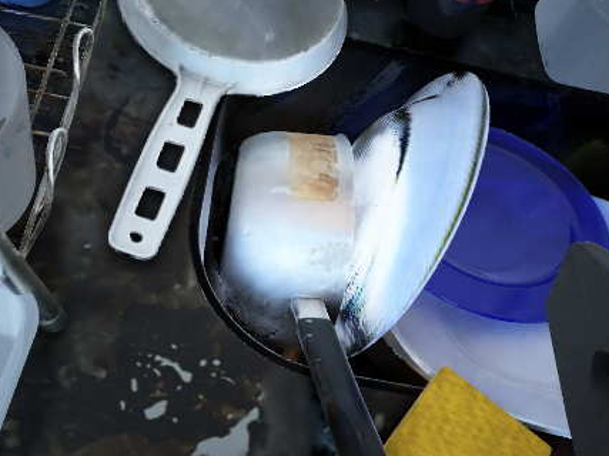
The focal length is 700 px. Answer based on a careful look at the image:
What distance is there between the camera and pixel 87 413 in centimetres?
38.6

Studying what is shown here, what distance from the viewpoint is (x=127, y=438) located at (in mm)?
386

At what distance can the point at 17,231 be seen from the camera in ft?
1.39

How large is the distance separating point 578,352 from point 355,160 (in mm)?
463

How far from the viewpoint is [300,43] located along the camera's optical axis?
1.635 feet

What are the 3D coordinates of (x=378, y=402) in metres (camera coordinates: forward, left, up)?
(0.430, -0.045, -0.106)

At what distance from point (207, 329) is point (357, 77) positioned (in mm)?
268

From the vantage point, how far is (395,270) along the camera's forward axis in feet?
1.49

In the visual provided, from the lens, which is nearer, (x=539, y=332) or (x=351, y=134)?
(x=539, y=332)

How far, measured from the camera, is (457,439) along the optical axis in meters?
0.40

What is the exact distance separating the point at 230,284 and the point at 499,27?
1.060 feet

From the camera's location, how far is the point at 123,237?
1.416 ft

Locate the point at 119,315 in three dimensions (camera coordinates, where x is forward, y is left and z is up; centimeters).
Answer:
(41.5, 11.2, -5.3)

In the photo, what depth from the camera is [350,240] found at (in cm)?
47.4

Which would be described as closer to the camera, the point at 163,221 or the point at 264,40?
the point at 163,221

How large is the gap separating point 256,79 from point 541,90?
0.24 metres

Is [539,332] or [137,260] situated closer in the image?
[137,260]
